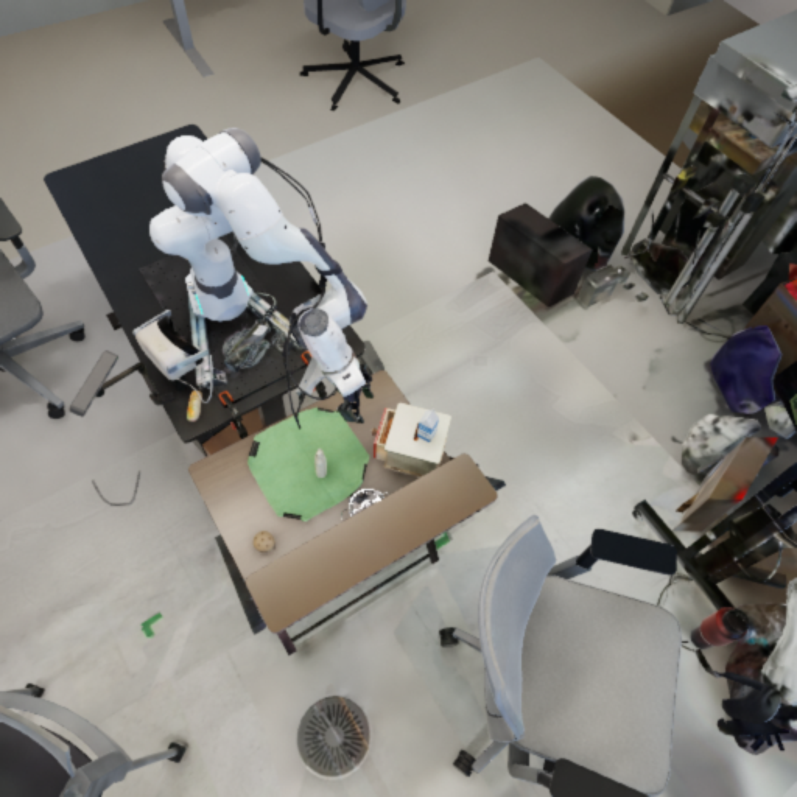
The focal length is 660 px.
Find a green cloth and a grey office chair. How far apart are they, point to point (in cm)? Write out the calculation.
Green cloth: pixel (277, 478), depth ≈ 176.9 cm
Grey office chair: pixel (584, 677), depth ≈ 176.7 cm
Difference across the image ≈ 98.5 cm
Depth difference = 176.9 − 176.7 = 0.2 cm
Total distance = √(difference across the image² + depth difference²) = √(98.5² + 0.2²) = 98.5 cm
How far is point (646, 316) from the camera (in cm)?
303.9
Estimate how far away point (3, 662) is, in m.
2.156
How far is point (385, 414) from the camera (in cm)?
177.7
